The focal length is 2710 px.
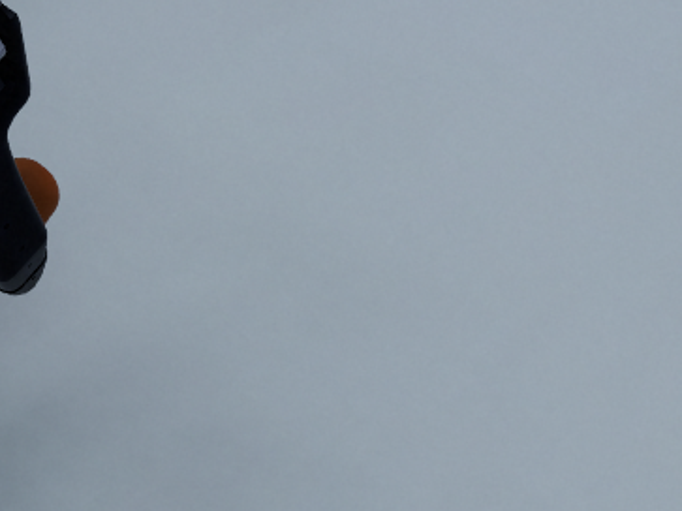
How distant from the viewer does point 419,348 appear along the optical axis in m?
0.60

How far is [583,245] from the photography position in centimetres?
62.7

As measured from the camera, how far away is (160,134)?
65.2 cm

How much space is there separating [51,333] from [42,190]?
0.06 m

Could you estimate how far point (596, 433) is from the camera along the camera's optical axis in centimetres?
58.3

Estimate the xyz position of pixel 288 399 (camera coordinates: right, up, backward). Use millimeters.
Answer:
(-11, -31, -588)

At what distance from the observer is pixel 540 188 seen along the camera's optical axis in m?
0.64

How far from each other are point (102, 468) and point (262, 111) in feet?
0.40

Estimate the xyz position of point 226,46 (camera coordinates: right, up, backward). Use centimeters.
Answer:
(-2.9, 5.2, -67.8)

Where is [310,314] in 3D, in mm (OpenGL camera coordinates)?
(-7, -13, -608)

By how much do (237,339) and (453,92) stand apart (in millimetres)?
101

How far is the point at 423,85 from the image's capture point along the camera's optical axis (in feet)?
2.19

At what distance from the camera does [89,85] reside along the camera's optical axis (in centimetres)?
66.5

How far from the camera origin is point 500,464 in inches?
22.65

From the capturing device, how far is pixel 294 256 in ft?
2.04

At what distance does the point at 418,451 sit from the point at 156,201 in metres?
0.10
